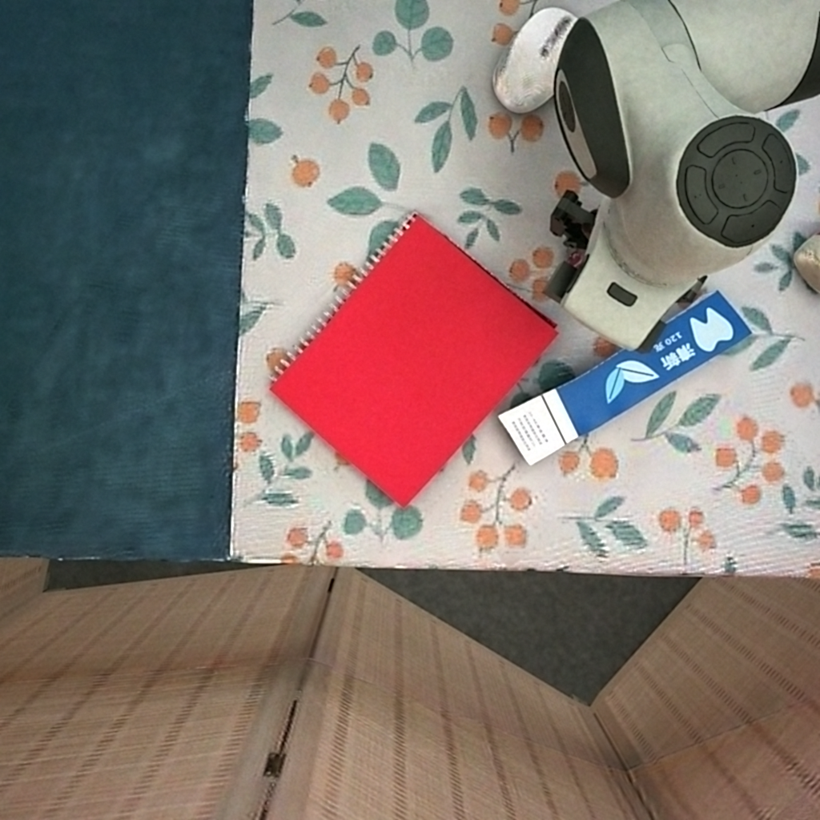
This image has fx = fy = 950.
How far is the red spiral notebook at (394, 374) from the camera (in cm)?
86.1
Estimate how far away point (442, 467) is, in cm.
85.3
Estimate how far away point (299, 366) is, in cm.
85.8
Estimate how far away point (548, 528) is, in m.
0.878
